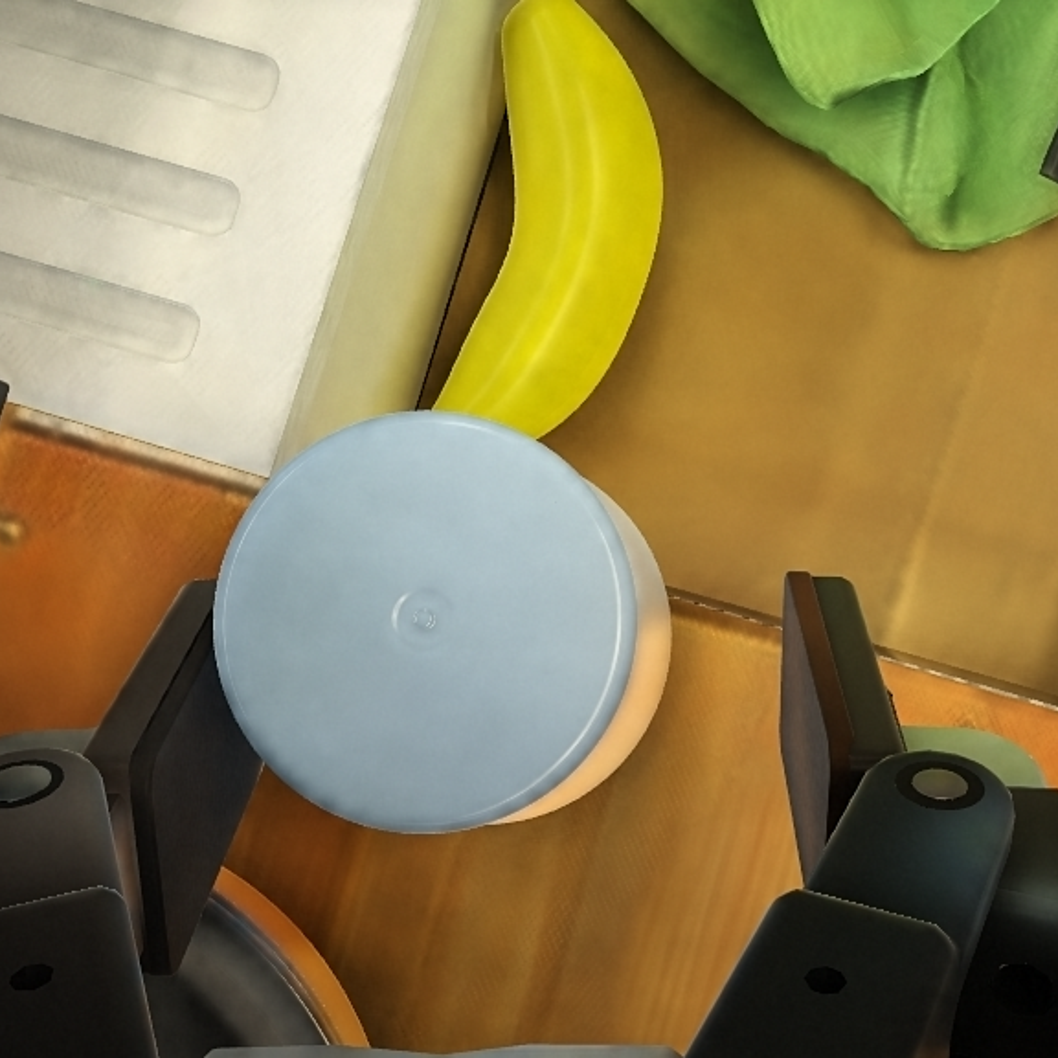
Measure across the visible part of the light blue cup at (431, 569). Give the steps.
Physical size ≈ 3.8 cm
Edge pixels: (405, 411), (475, 828)
Apparent size = √((475 - 405)² + (828 - 411)²) = 423 px
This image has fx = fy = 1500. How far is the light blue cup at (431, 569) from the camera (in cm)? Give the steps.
Distance = focal length · physical size / apparent size = 1500 · 3.8 / 423 = 13.5 cm
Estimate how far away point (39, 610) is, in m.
0.199
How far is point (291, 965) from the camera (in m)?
0.165
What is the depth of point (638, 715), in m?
0.174
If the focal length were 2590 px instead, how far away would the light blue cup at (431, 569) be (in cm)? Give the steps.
Distance = focal length · physical size / apparent size = 2590 · 3.8 / 423 = 23.3 cm
